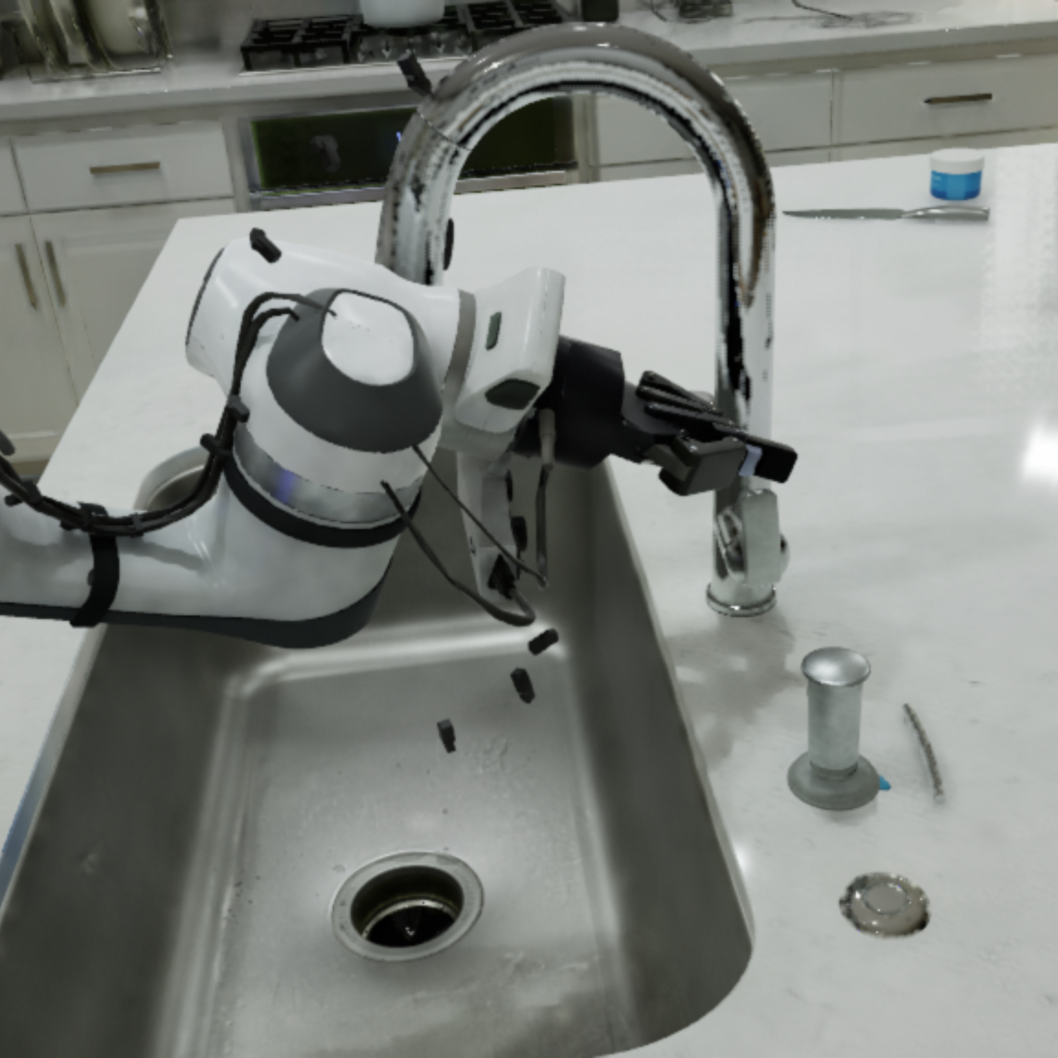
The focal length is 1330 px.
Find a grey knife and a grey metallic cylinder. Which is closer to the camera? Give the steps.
Grey knife: at (946, 212), depth ≈ 170.7 cm
Grey metallic cylinder: at (834, 742), depth ≈ 74.4 cm
Depths: 74.4 < 170.7
Closer to the camera: grey metallic cylinder
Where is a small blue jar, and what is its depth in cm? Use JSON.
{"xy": [952, 179], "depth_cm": 177.7}
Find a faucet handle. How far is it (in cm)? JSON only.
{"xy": [766, 562], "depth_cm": 85.5}
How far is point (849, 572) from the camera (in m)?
0.976
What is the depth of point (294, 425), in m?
0.616
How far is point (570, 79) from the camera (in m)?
0.767
